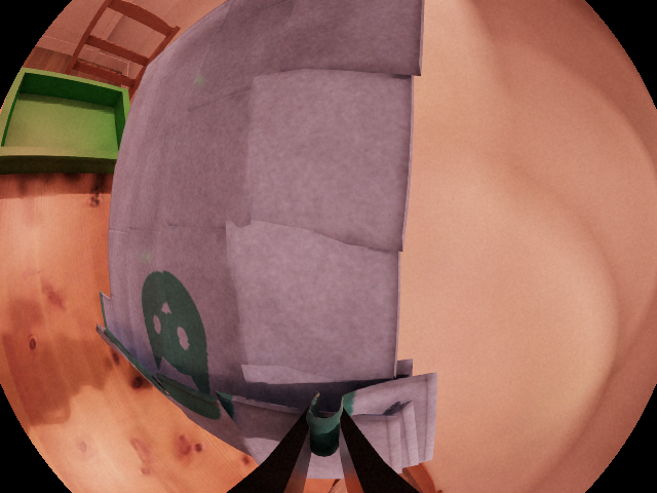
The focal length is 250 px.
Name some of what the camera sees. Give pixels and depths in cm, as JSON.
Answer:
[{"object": "chair", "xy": [120, 78], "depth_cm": 64.5}]

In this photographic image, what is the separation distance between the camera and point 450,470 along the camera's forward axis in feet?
1.705

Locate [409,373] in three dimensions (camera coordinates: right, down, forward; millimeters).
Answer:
(40, 63, 105)

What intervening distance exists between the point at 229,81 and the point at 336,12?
7.4cm

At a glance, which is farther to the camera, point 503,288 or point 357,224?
point 503,288

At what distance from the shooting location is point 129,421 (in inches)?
8.53

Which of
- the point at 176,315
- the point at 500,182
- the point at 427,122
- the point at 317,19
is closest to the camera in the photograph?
the point at 317,19

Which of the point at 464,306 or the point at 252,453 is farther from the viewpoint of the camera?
the point at 464,306

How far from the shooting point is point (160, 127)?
0.492ft

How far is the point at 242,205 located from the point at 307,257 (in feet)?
0.131

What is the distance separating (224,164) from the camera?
0.115 metres

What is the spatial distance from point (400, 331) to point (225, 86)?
1.995 feet

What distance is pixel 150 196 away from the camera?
0.152 m

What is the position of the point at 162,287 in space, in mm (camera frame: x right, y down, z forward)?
(-118, 29, 146)

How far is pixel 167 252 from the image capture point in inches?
5.51

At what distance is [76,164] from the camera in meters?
0.283

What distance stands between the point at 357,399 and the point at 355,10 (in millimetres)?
190

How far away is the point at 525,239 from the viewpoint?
17.81 inches
